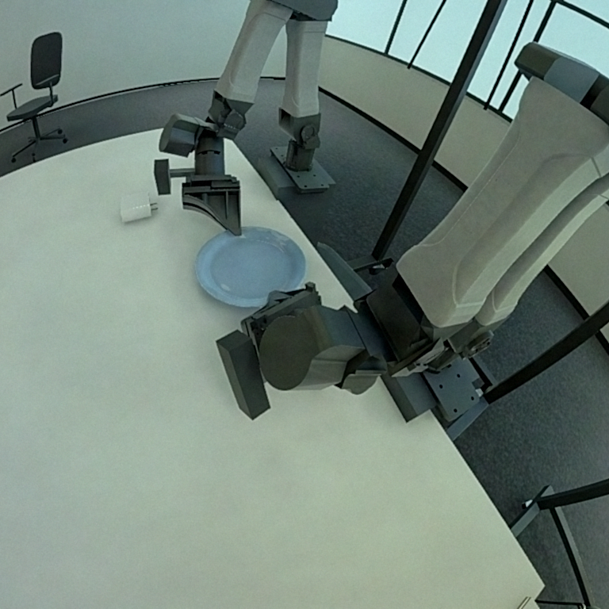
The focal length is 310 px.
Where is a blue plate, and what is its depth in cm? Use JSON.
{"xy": [231, 281], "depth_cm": 44.4}
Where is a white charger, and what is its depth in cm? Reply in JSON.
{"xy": [141, 202], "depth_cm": 49.5}
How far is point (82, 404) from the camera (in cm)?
29.7
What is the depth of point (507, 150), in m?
0.148
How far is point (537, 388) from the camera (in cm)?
145.8
